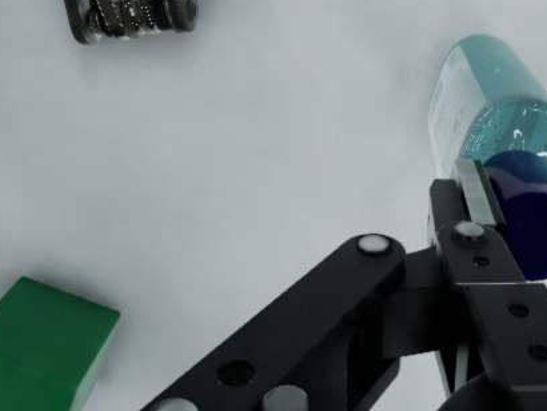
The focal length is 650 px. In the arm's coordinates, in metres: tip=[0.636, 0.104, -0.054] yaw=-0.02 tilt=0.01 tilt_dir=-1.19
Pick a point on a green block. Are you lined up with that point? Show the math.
Green block: pixel (55, 360)
Going straight down, the gripper lands at: (504, 174)
Offset right in the picture ≈ -0.165 m
Offset up in the picture ≈ -0.108 m
Picture right, in the arm's axes = (cos(yaw), sin(yaw)) = (cos(-0.02), sin(-0.02)) = (1.000, -0.020)
Picture up, in the arm's axes = (-sin(yaw), cos(yaw)) = (0.020, 1.000)
Move = offset right × picture right + offset up × picture up = -0.165 × (1.000, -0.020) + (-0.108) × (0.020, 1.000) = (-0.167, -0.105) m
New position = tip + move = (0.636, 0.104) + (-0.167, -0.105) = (0.469, -0.001) m
Length of the move = √((-0.167)² + (-0.105)²) = 0.197 m
Lined up (within 0.02 m)? 0.197 ≥ 0.02, so no
